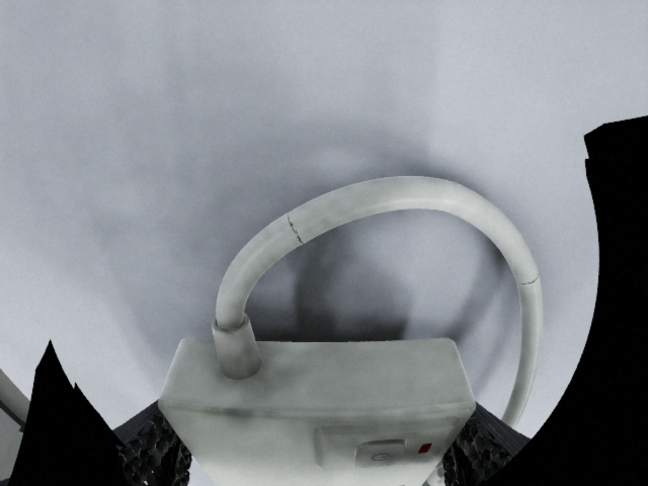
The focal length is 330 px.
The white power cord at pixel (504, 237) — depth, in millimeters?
74 mm
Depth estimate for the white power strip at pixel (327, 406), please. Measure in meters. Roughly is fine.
0.07 m
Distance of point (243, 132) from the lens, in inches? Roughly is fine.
3 in
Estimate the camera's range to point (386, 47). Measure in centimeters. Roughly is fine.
6 cm
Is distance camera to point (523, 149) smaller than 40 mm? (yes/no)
no
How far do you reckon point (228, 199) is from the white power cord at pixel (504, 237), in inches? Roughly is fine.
3 in
